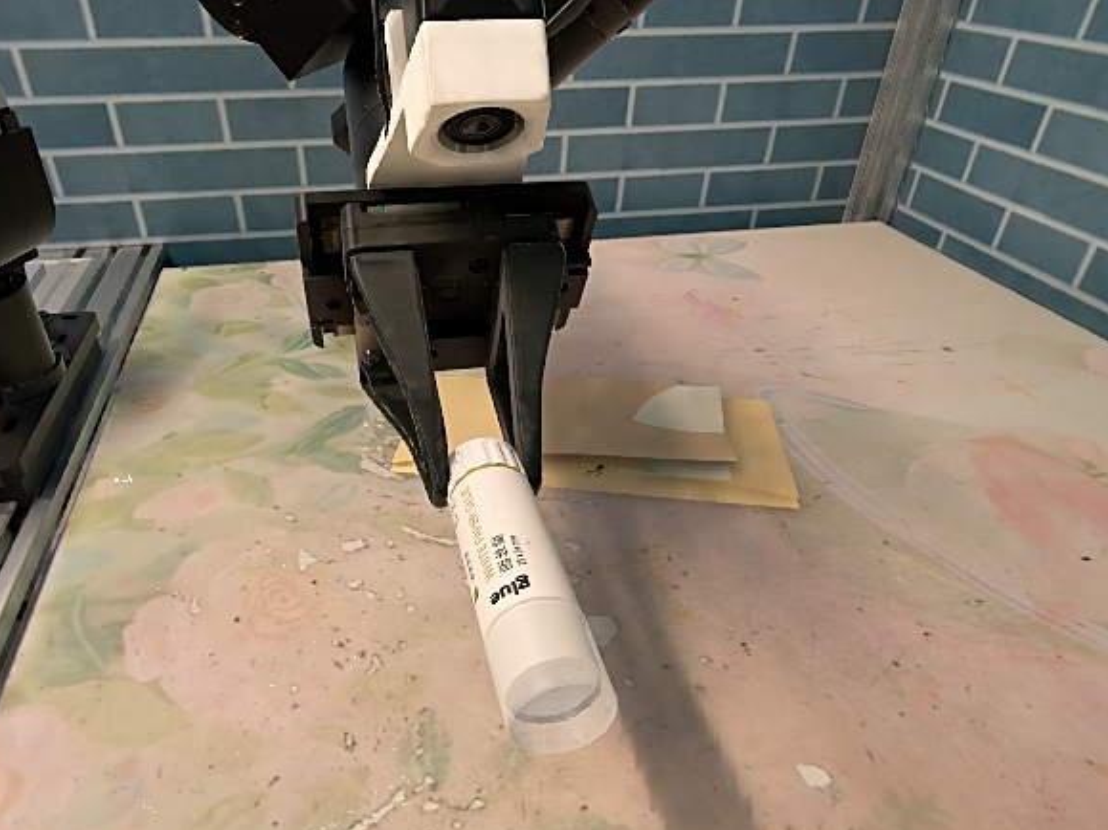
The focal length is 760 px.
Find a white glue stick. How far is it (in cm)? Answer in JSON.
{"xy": [488, 505], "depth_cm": 20.8}
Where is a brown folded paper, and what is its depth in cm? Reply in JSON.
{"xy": [676, 423], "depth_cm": 45.4}
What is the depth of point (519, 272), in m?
0.24
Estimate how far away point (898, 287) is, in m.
0.64
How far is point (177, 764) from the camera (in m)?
0.28
